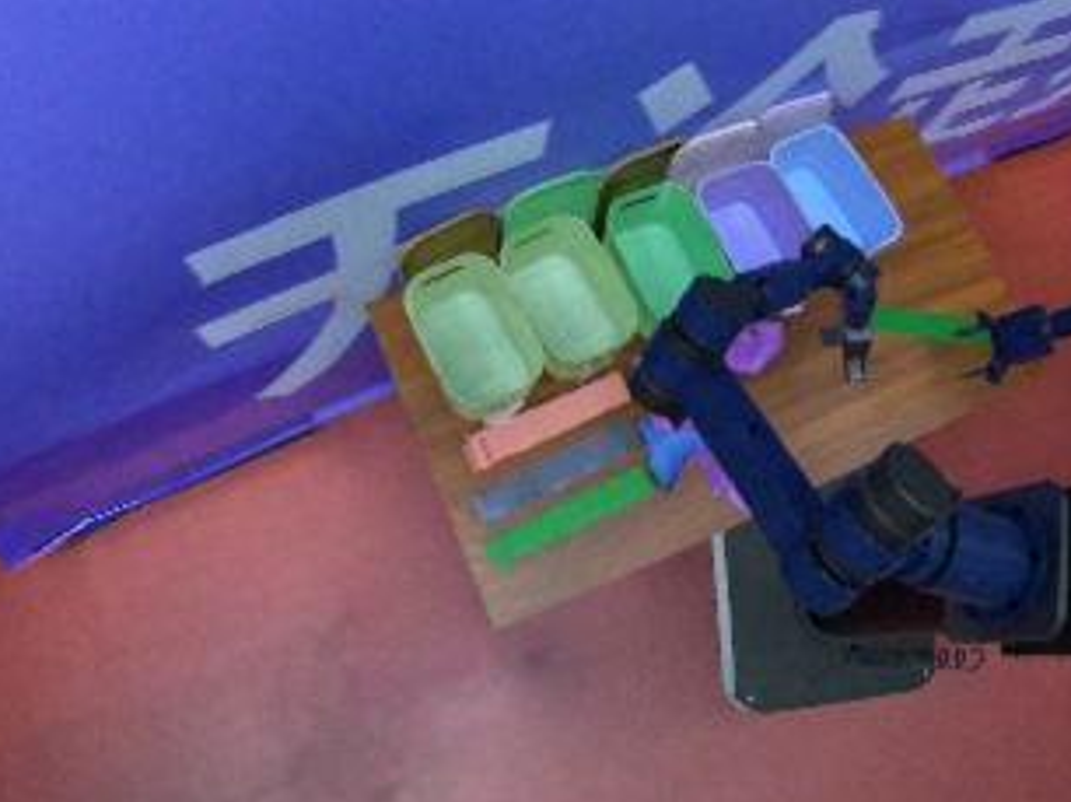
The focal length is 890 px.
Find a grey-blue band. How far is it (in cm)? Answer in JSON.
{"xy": [579, 464], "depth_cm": 146.4}
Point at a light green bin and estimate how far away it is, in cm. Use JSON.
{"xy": [575, 306], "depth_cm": 152.7}
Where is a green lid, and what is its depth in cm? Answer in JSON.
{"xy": [523, 208], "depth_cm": 136.7}
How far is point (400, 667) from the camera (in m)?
2.12
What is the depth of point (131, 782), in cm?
207.7
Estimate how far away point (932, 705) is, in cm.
203.7
